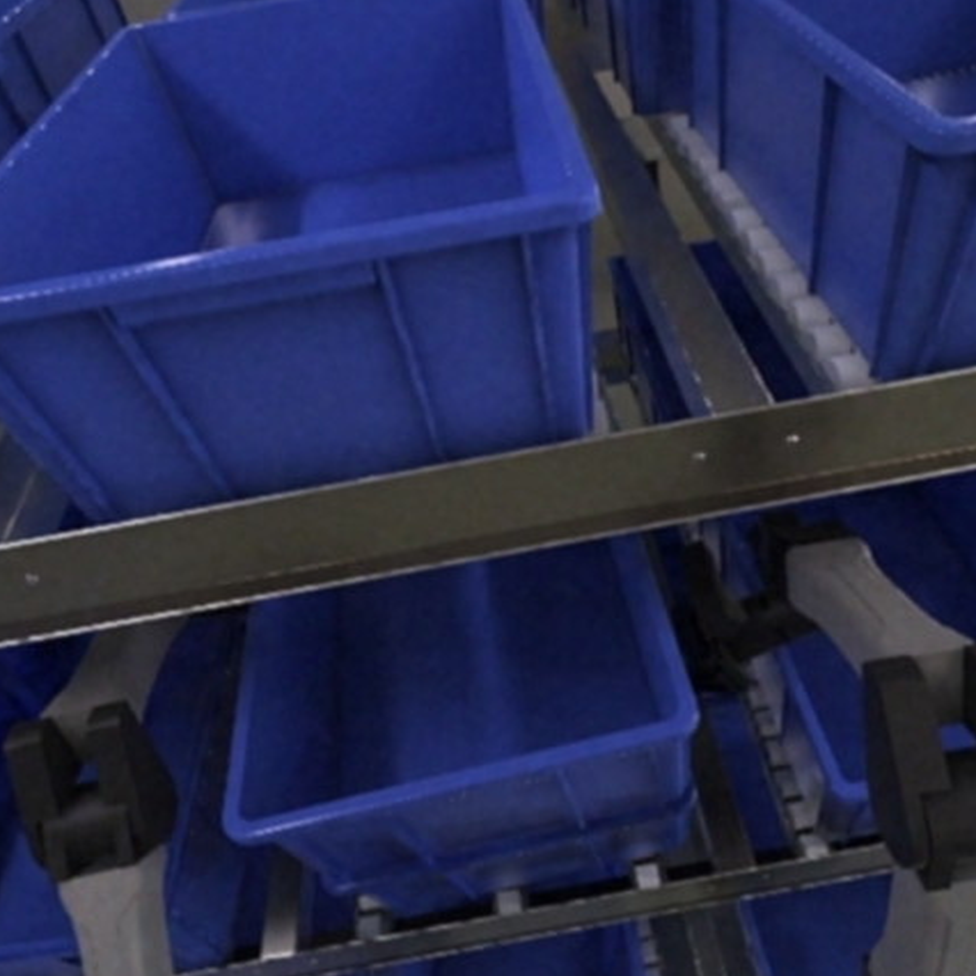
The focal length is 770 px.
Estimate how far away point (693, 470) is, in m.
0.503
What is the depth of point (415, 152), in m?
0.810
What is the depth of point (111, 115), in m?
0.637
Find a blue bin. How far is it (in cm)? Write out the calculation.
Location: (441, 887)
Opposite edges: (369, 898), (689, 810)
Size in the image = √((689 - 369)² + (898 - 810)²) = 332 px
Physical size ≈ 32.9 cm
Distance = focal length · physical size / size in the image = 770 · 32.9 / 332 = 76.3 cm
